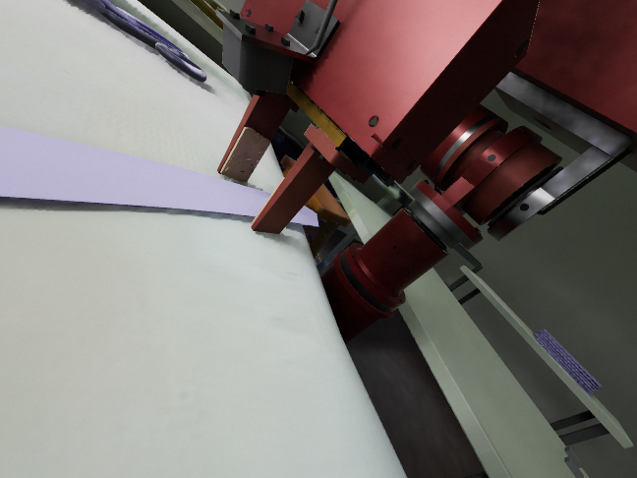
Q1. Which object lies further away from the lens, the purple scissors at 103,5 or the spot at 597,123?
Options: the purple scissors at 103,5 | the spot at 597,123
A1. the purple scissors at 103,5

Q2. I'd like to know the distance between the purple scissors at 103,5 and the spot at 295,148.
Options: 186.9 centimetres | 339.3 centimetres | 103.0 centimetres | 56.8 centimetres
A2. 103.0 centimetres

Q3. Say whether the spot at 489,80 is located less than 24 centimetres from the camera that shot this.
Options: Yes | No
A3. Yes

